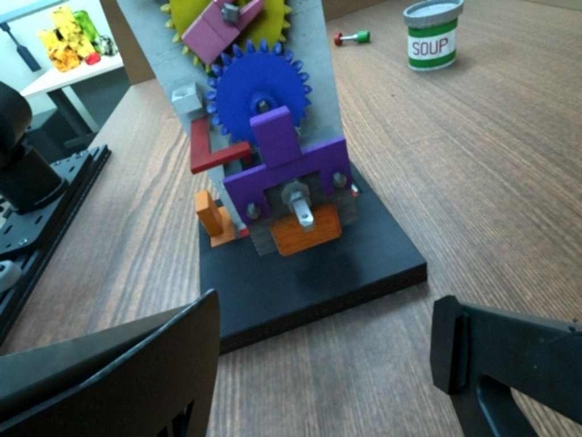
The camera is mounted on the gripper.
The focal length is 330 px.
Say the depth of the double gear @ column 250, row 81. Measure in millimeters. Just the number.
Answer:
188
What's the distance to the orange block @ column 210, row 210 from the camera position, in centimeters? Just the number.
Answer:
27.9
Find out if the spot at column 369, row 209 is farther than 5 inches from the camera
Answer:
Yes.
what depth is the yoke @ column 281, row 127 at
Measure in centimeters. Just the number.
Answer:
16.3
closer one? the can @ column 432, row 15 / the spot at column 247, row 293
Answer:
spot at column 247, row 293
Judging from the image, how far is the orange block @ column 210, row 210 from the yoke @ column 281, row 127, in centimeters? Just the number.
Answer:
13.7
